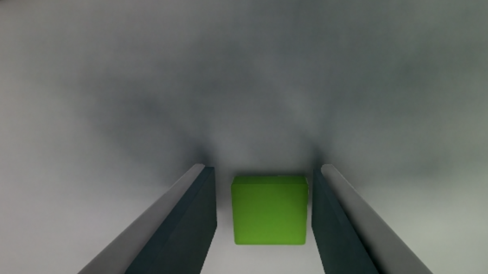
### Ignoring left-right and up-down, how far ahead of the fingers along the tool axis is the surface at (21, 242), in centimetres?
About 1.0 centimetres

### Is the surface at (375, 182) within 2 centimetres of the gripper's line of approach? (yes/no)
No

### Please report the distance between the lens and the surface at (375, 182). (in centimetres)
About 8.1 centimetres

### how far left-right is the surface at (21, 242) relative to the hand
(in centimetres)
Left: 9.6 centimetres

### Does the hand have to go higher or lower in its camera image to point at the surface at (21, 242)?
Down

